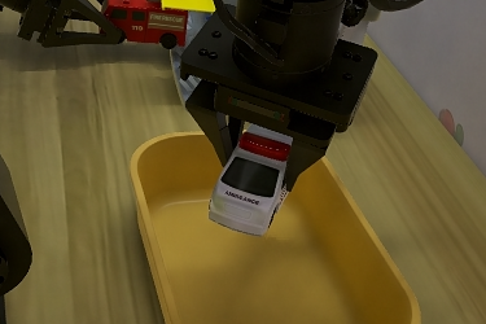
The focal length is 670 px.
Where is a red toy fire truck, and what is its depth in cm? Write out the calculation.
Location: (136, 18)
Opposite edges: (103, 14), (186, 23)
Apparent span = √((186 - 103)² + (23 - 14)²) = 83 px
Real span ≈ 8.8 cm
Depth = focal length × real span / apparent span = 670 × 8.8 / 83 = 71.0 cm
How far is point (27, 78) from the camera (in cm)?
69.9
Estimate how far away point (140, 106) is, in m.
0.69
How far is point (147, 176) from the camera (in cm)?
54.1
